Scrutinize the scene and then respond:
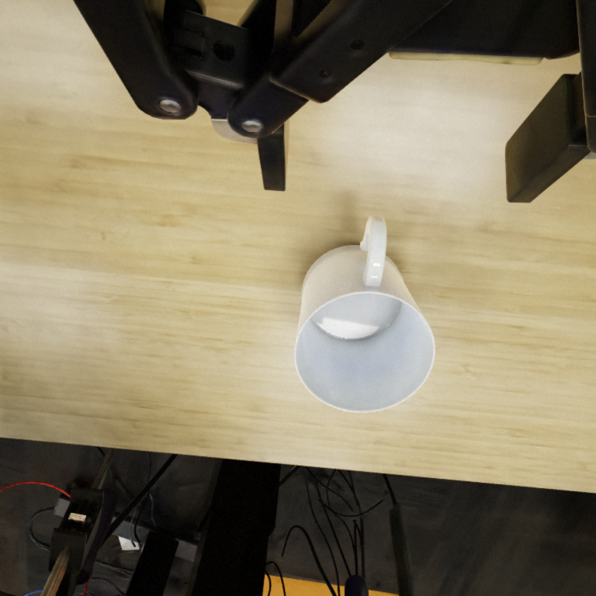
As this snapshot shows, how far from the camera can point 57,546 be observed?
32.9 centimetres

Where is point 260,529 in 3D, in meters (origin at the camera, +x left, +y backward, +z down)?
(0.043, -0.542, 0.264)

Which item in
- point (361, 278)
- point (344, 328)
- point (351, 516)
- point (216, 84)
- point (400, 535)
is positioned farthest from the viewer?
point (351, 516)

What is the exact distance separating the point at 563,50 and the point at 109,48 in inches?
3.33

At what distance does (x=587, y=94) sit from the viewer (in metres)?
0.090

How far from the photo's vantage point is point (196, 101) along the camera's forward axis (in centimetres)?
10.7

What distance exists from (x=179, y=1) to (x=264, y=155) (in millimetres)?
41

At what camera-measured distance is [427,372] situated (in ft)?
0.815

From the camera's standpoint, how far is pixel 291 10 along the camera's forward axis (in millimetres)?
90

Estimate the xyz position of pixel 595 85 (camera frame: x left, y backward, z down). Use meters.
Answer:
(-0.055, -0.087, -0.039)

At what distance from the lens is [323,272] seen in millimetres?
277

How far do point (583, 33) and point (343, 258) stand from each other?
21.0cm

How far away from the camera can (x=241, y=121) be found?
0.111 meters

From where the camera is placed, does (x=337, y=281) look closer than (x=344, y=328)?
Yes

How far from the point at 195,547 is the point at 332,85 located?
5.023 ft

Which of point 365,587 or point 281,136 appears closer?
point 281,136

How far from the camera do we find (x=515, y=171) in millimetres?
150

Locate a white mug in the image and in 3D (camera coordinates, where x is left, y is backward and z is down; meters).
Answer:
(351, 312), at (-0.035, -0.313, 0.009)
